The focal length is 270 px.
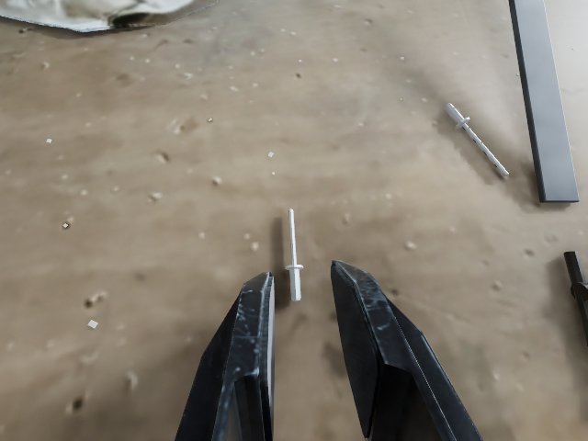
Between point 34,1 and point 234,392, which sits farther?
point 34,1

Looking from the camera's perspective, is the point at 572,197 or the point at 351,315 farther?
the point at 572,197

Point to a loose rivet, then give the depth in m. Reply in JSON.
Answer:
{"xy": [458, 121], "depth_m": 0.143}

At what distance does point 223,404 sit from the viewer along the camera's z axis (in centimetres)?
4.6

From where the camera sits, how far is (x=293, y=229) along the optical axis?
0.12 m

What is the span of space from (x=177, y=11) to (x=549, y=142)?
0.22 m

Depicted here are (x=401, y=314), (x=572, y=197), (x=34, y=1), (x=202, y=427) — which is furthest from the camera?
(x=34, y=1)

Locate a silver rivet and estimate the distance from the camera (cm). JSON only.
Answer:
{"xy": [296, 295], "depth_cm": 10.8}

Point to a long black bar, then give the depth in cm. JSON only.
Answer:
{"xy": [532, 25], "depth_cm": 14.2}

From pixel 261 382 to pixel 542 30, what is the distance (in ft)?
0.69

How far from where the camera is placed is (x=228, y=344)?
6.4 centimetres

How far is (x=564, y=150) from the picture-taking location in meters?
0.13

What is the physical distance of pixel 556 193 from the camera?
0.422 ft

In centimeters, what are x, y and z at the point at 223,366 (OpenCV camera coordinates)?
(-1.5, 3.2, 5.9)

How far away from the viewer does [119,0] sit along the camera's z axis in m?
0.16

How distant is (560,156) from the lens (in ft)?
0.43

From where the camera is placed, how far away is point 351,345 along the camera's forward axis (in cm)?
7.3

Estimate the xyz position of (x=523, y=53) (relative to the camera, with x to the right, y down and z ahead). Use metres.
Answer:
(0.118, -0.086, 0.139)

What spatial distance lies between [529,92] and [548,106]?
0.46 inches

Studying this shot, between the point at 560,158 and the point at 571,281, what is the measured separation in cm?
6.0
